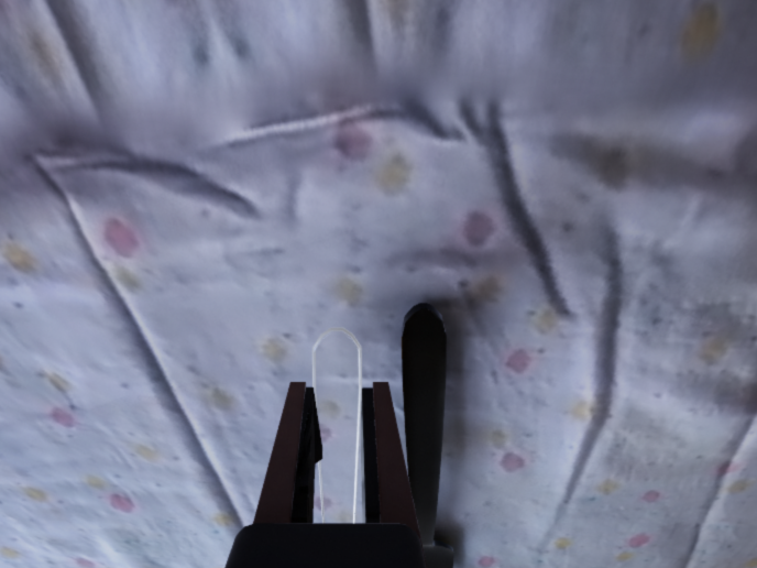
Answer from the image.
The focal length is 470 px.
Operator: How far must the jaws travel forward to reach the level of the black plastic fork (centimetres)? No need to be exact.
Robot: 1 centimeter ahead.
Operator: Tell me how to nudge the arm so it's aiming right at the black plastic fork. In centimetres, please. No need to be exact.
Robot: Roughly 2 centimeters right and 2 centimeters up.
